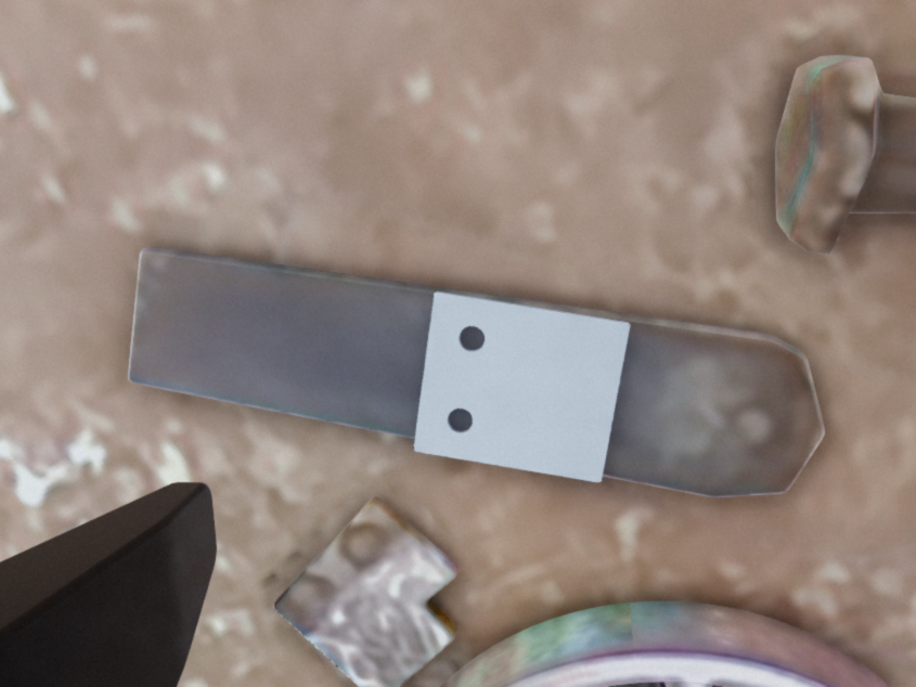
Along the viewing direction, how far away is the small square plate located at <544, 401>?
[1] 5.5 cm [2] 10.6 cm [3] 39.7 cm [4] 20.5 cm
4
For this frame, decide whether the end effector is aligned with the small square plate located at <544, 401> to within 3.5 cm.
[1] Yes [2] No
1
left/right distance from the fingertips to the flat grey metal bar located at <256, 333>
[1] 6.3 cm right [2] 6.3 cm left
2
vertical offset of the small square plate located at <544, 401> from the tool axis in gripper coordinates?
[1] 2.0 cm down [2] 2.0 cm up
1
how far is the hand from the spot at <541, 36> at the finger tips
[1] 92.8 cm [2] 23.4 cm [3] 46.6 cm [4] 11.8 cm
4
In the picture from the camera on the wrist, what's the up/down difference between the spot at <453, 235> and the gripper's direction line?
1.4 cm up.
